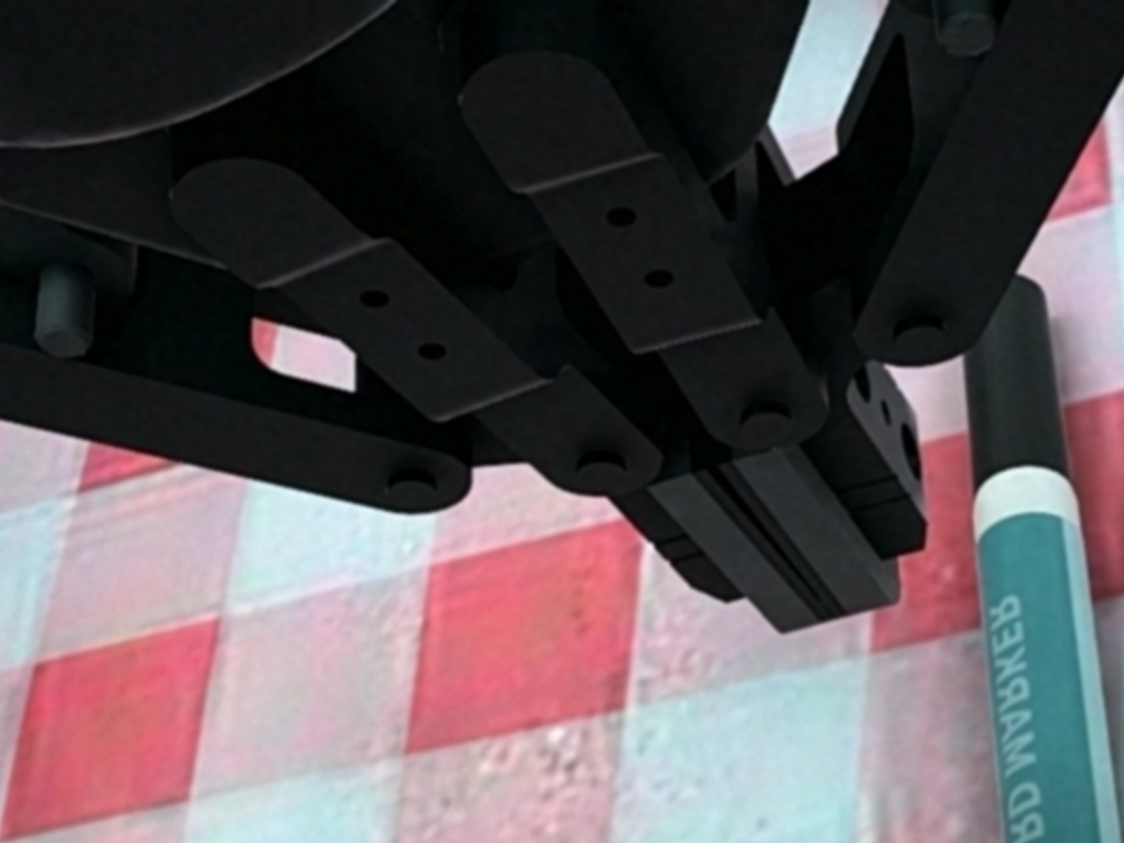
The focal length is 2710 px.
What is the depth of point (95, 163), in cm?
22.6
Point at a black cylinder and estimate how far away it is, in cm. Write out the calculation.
Position in the image: (1024, 401)
Edges: (965, 390), (1057, 383)
Size in pixels = sqrt((1057 - 965)^2 + (390 - 383)^2) = 92 px
Real size ≈ 1.4 cm
Distance = focal length * real size / size in pixels = 2710 * 1.4 / 92 = 41.2 cm
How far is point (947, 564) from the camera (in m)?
0.414
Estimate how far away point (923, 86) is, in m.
0.233
